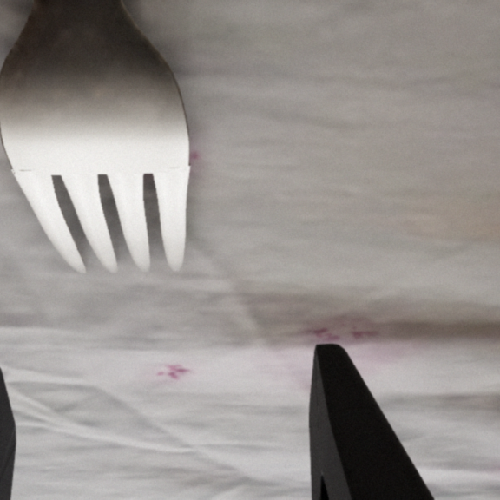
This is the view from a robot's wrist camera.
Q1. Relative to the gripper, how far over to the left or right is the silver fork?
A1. 0.3 in to the left

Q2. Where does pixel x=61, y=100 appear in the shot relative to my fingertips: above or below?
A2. above

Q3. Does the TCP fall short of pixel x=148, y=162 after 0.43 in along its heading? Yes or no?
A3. yes

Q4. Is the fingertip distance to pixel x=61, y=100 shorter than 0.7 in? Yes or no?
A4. no

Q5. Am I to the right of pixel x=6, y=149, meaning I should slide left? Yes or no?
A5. yes

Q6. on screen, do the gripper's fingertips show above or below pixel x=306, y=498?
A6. above

